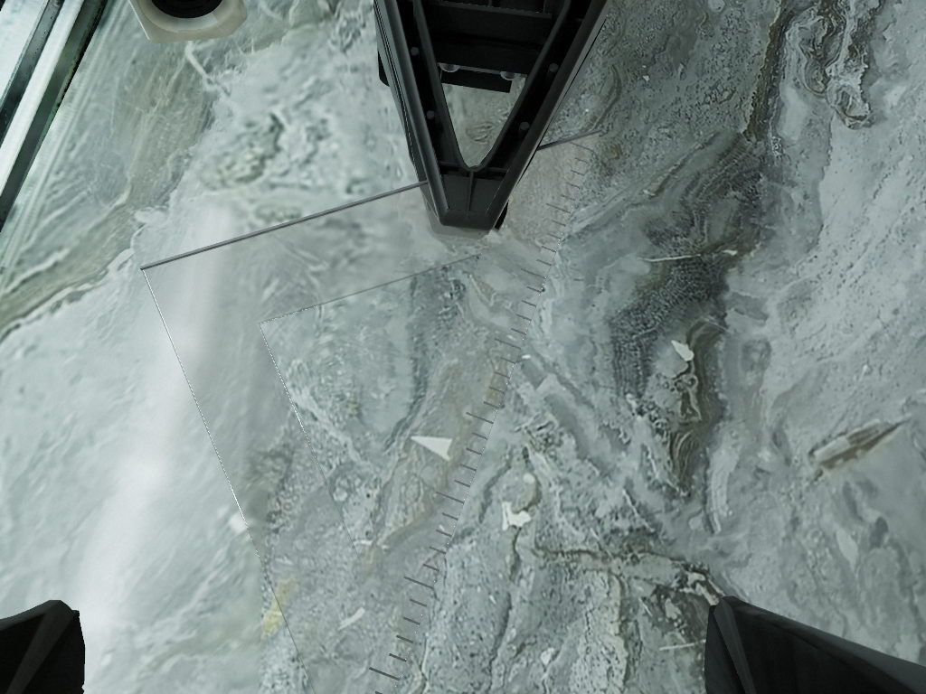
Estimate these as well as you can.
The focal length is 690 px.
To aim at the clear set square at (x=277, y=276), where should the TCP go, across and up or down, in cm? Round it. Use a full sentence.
In its own frame, the gripper should go toward the clear set square at (x=277, y=276) by 4 cm left and 5 cm up.
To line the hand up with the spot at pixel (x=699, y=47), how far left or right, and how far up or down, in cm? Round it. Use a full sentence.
Aiming the tool tip at the spot at pixel (x=699, y=47) without moving forward requires 15 cm right and 16 cm up.
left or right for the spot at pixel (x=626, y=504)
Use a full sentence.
Measured against the claw, the spot at pixel (x=626, y=504) lies right.
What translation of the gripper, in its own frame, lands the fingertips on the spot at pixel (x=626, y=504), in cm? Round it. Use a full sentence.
Measured from the fingertips in gripper coordinates, the spot at pixel (x=626, y=504) lies 9 cm right, 7 cm down and 21 cm forward.
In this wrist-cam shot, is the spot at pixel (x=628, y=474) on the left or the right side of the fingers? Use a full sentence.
The lateral correction needed for the spot at pixel (x=628, y=474) is to the right.
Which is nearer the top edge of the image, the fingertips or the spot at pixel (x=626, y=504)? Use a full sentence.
The spot at pixel (x=626, y=504) is nearer the top of the image than the fingertips.
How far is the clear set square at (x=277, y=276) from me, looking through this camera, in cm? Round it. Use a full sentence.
From the look of it, the clear set square at (x=277, y=276) is 17 cm from the camera.
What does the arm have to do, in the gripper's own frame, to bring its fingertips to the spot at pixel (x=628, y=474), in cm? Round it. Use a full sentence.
Measured from the fingertips in the gripper frame, the spot at pixel (x=628, y=474) lies 9 cm right, 6 cm down and 22 cm forward.
